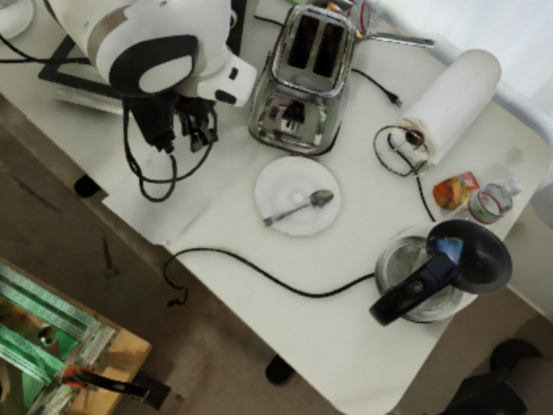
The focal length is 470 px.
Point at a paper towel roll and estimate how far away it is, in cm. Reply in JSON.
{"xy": [431, 122], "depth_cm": 94.0}
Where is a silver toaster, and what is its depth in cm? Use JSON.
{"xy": [301, 108], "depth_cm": 85.6}
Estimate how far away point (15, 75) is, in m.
0.947
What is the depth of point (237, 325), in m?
1.533
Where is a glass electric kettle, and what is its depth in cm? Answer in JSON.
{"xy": [463, 267], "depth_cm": 68.9}
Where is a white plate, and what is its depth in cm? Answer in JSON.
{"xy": [285, 184], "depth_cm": 94.2}
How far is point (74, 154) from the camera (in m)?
0.894
